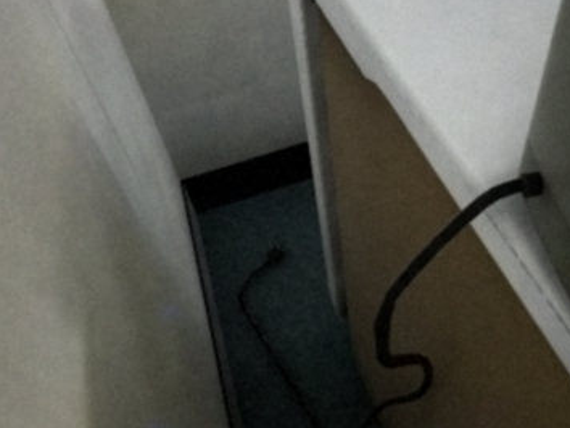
* **the black power cord at 437,243 depth value:** 213 mm.
* **measured depth of point 417,301:** 417 mm.
* **point 321,366 distance from lens:** 923 mm.
* **point 424,404 or point 390,423 in front:** Point 424,404.
* **Euclidean point 290,224–the black power cord at 437,243:** 911 mm.
* **farther from camera (point 251,187 vs point 440,258):** Point 251,187.
* **distance camera to point 290,224:** 1124 mm.
